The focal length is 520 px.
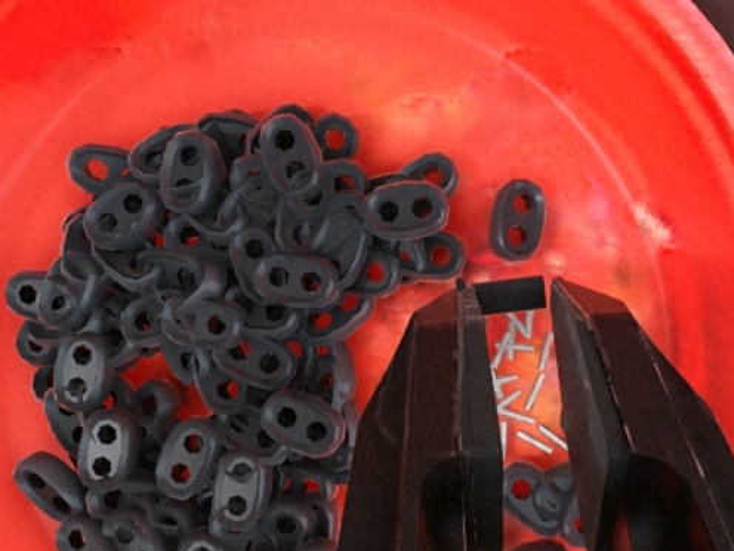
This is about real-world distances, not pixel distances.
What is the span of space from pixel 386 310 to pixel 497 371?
0.034 metres

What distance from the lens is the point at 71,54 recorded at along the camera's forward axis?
0.157 m

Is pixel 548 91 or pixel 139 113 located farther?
pixel 139 113

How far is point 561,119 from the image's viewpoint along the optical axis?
5.28 inches

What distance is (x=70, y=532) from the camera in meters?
0.141

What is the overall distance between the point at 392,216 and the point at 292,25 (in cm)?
6.2

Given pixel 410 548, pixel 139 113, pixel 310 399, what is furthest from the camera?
pixel 139 113

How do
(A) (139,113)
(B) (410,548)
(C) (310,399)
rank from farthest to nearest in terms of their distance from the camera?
(A) (139,113) → (C) (310,399) → (B) (410,548)

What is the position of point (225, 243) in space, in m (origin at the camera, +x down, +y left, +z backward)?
(-0.007, 0.035, -0.142)

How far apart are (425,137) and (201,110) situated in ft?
0.208

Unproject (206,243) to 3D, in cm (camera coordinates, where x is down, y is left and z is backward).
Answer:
(-0.7, 4.0, -14.4)

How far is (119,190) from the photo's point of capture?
14.6 centimetres

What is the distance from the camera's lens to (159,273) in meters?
0.145

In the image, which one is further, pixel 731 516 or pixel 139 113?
pixel 139 113

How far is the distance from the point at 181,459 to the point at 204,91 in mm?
100

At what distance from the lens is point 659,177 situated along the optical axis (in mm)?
119

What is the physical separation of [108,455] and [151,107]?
0.095 metres

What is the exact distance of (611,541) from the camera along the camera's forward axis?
0.200 feet

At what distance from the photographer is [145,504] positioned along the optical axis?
140mm

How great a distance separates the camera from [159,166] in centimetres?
14.9

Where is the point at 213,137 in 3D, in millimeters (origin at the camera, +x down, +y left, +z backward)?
(-36, 39, -149)

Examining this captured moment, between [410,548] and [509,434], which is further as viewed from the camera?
[509,434]

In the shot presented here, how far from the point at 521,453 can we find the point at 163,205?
0.114m
